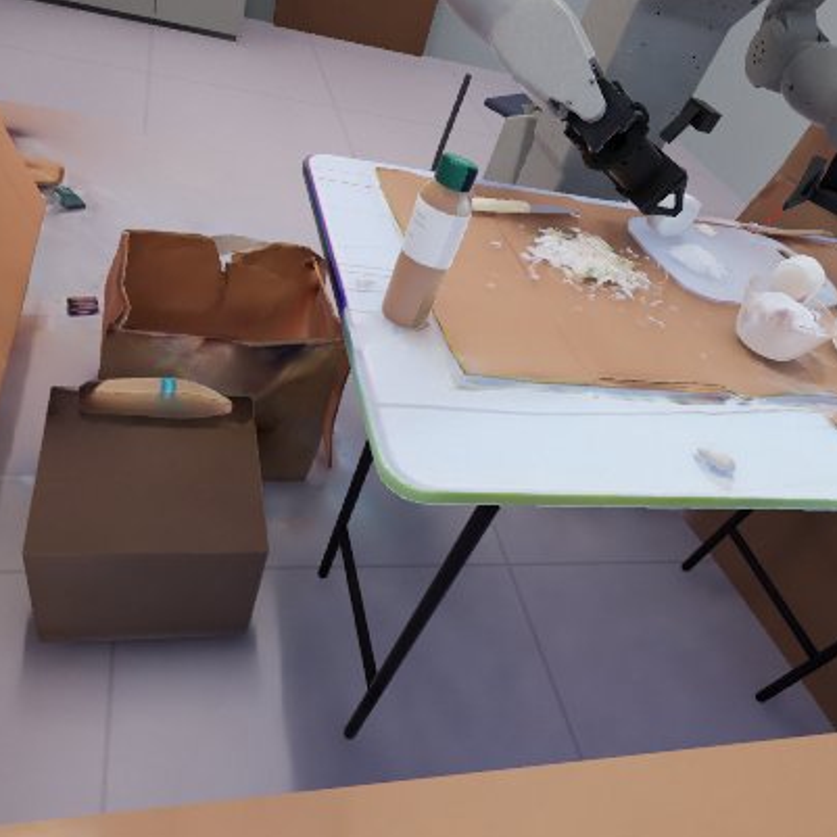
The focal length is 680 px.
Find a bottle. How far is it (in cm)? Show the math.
Pixel: (441, 216)
Edge pixels: (398, 327), (450, 190)
Apparent size = sqrt((450 - 398)^2 + (327 - 190)^2) = 147 px
Real size ≈ 14.2 cm
Depth = focal length * real size / apparent size = 680 * 14.2 / 147 = 65.7 cm
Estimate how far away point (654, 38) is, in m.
1.104
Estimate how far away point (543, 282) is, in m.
0.828
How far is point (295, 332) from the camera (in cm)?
157.3
